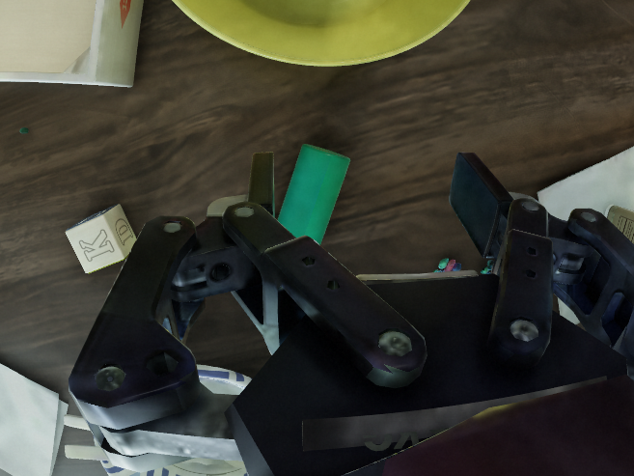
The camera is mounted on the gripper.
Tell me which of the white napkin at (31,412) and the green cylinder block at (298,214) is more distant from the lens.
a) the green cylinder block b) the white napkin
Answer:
b
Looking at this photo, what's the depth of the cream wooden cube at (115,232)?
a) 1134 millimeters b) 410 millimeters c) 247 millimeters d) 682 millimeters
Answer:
c
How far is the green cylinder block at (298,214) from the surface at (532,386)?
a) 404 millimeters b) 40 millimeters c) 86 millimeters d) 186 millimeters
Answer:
d
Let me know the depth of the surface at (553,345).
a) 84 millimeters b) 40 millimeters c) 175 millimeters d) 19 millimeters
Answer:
a
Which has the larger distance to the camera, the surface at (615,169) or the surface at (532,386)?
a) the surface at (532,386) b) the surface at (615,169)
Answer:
b
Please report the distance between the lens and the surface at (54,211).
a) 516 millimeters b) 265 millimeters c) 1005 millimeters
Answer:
b
